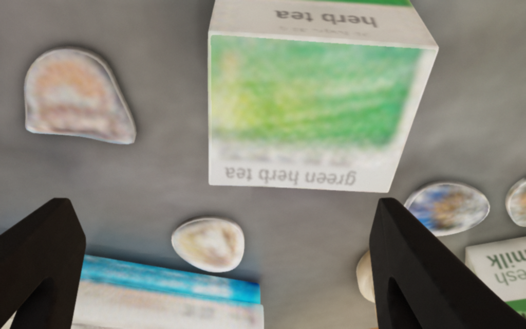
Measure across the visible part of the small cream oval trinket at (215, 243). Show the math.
Actual size ≈ 5.6 cm
Endpoints: (172, 243), (244, 243)
Apparent size = 244 - 172 = 72 px
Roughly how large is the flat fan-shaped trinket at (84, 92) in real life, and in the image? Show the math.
Actual size ≈ 5.5 cm
Endpoints: (24, 85), (124, 98)
Apparent size = sqrt((124 - 24)^2 + (98 - 85)^2) = 101 px
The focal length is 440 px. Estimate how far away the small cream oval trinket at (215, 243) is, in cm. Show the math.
Depth = focal length * actual size / apparent size = 440 * 5.6 / 72 = 34.2 cm
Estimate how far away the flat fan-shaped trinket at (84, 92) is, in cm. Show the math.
Depth = focal length * actual size / apparent size = 440 * 5.5 / 101 = 24.0 cm
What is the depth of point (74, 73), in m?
0.24
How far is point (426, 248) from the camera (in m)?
0.07
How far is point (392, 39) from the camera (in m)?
0.16
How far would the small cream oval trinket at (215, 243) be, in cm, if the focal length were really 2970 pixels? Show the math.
Depth = focal length * actual size / apparent size = 2970 * 5.6 / 72 = 231.0 cm
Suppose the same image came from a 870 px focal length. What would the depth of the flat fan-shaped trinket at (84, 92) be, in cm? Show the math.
Depth = focal length * actual size / apparent size = 870 * 5.5 / 101 = 47.4 cm
